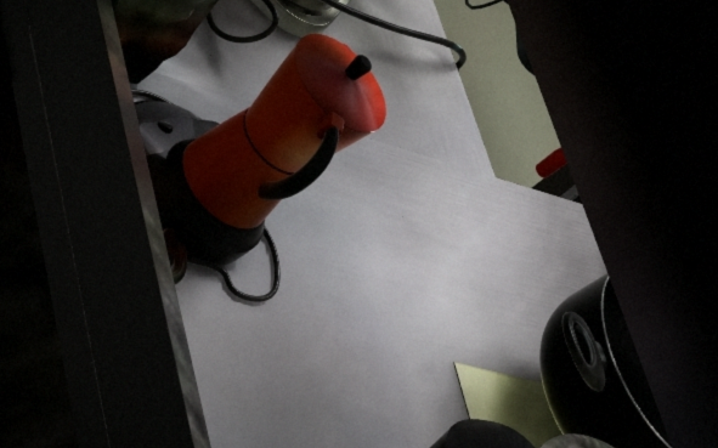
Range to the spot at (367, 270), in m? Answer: 1.71 m
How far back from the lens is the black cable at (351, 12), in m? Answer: 1.85 m
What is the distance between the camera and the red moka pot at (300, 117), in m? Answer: 1.43 m
